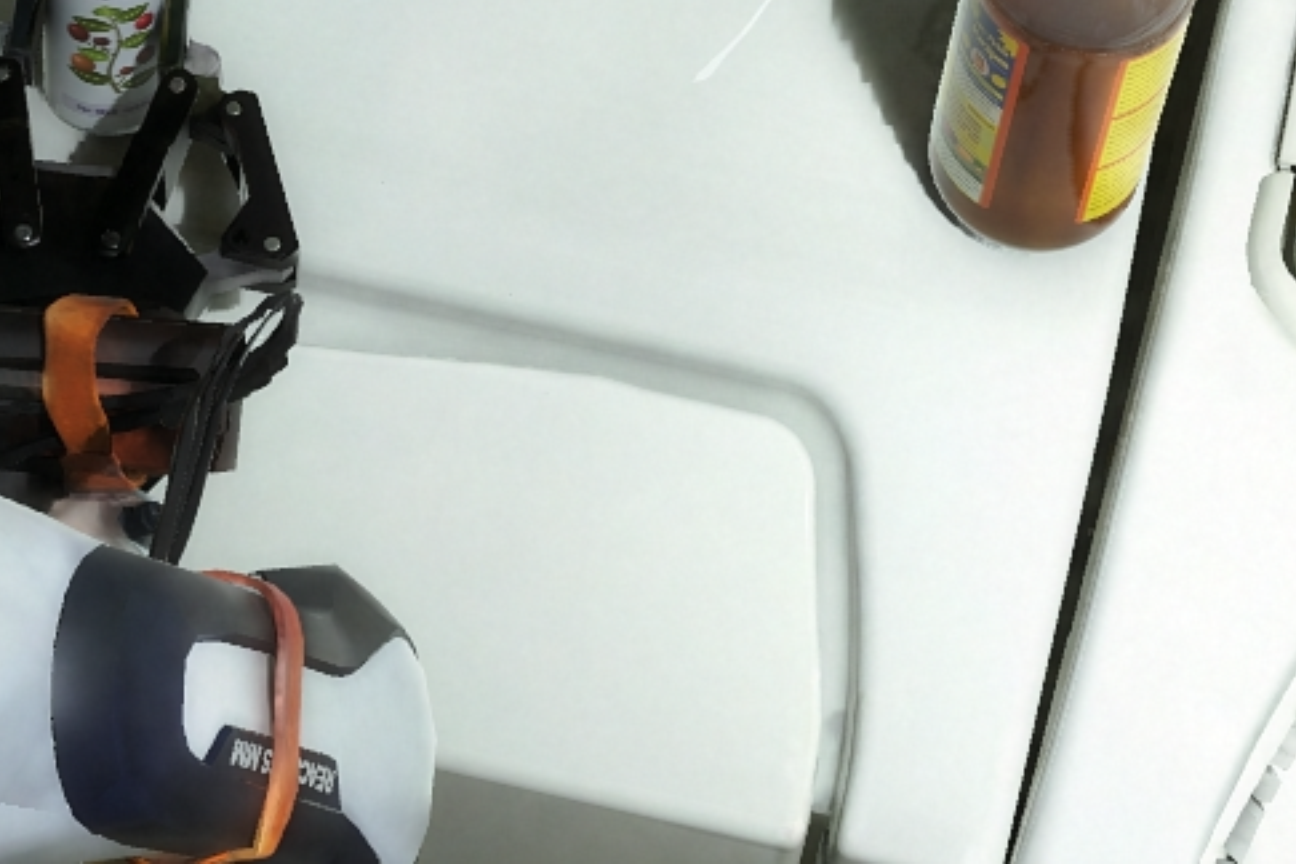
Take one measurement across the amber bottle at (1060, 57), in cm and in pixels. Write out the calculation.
Actual size ≈ 6.9 cm
Edges: (952, 29), (1167, 86)
Size in pixels = √((1167 - 952)² + (86 - 29)²) = 222 px
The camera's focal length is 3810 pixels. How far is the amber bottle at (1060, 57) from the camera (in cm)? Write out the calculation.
Depth = focal length · actual size / size in pixels = 3810 · 6.9 / 222 = 118.4 cm
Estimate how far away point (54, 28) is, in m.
1.191
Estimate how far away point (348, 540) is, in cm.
120.2
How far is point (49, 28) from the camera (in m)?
1.194
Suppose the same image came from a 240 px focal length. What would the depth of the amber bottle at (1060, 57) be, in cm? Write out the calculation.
Depth = focal length · actual size / size in pixels = 240 · 6.9 / 222 = 7.5 cm
